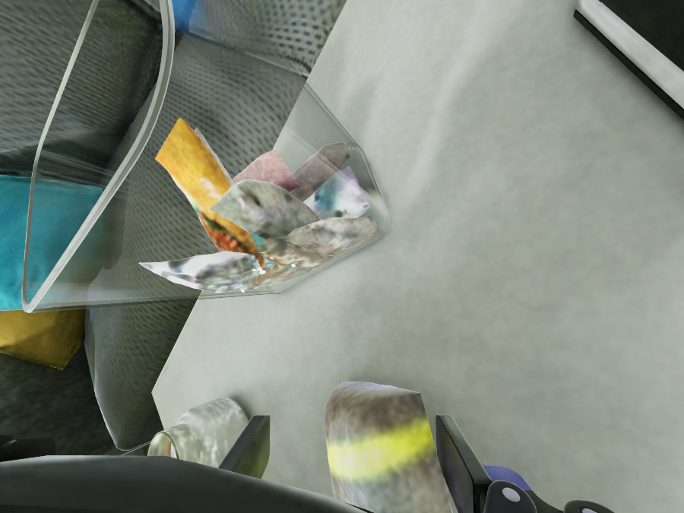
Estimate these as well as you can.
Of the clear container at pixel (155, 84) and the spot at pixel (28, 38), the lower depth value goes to the clear container at pixel (155, 84).
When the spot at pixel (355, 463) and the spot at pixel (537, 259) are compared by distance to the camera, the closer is the spot at pixel (355, 463).
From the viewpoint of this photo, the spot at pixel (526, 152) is 139 millimetres away.
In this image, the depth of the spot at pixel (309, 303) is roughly 221 millimetres.
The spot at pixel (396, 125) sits 192 millimetres from the camera.
